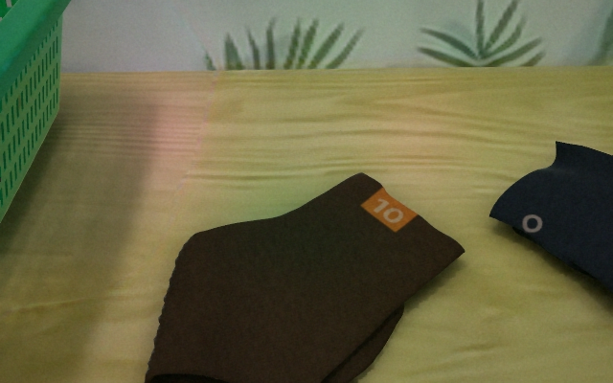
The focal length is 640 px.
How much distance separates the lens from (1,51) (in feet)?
0.84

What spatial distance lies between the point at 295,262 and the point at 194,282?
4.9cm

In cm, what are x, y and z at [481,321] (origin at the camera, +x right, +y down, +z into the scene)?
(7.9, 5.9, 29.1)

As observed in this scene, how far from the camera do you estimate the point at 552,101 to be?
0.45 metres

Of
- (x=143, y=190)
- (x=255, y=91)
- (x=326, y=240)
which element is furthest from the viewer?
(x=255, y=91)

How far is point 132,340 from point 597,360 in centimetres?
20.1

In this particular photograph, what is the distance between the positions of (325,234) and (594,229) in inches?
5.23

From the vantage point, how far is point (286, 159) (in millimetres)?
391

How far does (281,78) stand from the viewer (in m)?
0.47

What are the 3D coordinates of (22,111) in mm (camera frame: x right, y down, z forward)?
(-149, -42, 336)

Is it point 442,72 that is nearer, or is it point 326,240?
point 326,240

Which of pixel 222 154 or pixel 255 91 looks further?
pixel 255 91

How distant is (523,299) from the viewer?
11.89 inches

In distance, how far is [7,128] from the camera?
31.8 centimetres

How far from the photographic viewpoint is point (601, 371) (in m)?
0.27

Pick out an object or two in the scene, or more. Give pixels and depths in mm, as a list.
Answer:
- brown sock (292,274): 300 mm

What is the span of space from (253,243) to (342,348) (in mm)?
73

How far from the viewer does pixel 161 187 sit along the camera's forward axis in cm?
36.8
